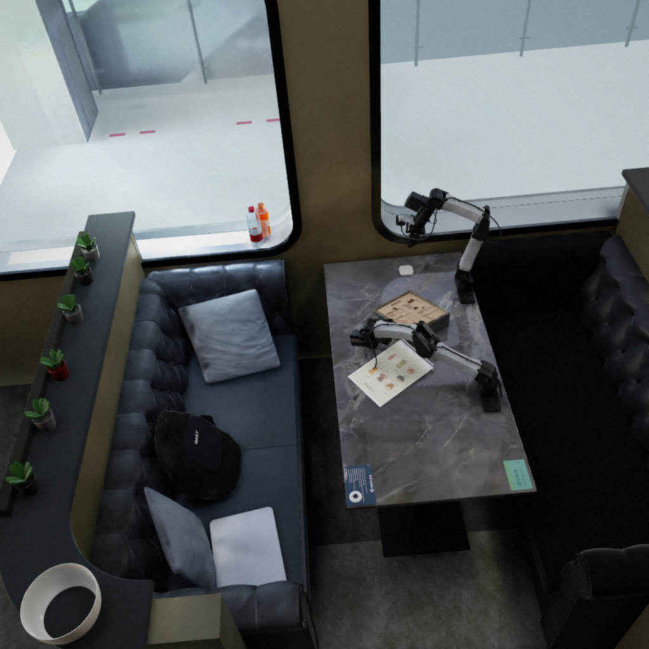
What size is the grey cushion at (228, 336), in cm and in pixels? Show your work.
Actual size ~ 39.4 cm
Endpoints: (219, 298), (239, 376)
Size in the image = sqrt((239 - 219)**2 + (376 - 298)**2) = 81 px
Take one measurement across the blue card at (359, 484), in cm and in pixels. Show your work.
Actual size ~ 10.7 cm
Endpoints: (345, 486), (373, 484)
Size in the image = sqrt((373 - 345)**2 + (486 - 484)**2) = 28 px
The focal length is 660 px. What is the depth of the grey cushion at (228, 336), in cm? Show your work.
Depth = focal length * actual size / size in the image = 660 * 39.4 / 81 = 321.0 cm
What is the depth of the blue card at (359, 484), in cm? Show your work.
Depth = focal length * actual size / size in the image = 660 * 10.7 / 28 = 252.2 cm
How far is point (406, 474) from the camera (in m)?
2.506
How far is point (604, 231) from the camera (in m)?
3.278
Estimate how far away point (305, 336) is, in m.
3.742
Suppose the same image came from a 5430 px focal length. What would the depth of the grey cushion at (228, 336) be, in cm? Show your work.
Depth = focal length * actual size / size in the image = 5430 * 39.4 / 81 = 2641.3 cm
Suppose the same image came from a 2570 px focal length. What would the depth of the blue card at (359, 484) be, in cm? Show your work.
Depth = focal length * actual size / size in the image = 2570 * 10.7 / 28 = 982.1 cm
